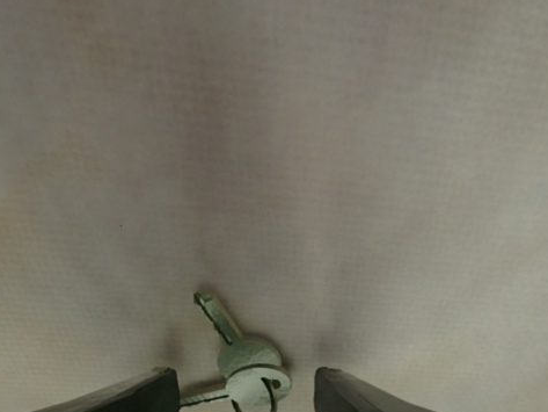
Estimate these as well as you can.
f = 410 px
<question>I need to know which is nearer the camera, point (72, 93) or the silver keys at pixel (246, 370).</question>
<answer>Pretty sure it's point (72, 93).</answer>
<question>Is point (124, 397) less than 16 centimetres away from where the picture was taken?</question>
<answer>Yes</answer>
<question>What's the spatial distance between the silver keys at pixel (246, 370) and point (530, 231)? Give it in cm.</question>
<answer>The distance is about 7.3 centimetres.</answer>
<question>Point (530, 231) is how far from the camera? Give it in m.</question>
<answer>Estimated at 0.089 metres.</answer>
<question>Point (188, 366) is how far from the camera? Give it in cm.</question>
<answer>It's 10.7 centimetres away.</answer>
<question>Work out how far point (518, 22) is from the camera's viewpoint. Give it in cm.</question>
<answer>That's 6.8 centimetres.</answer>
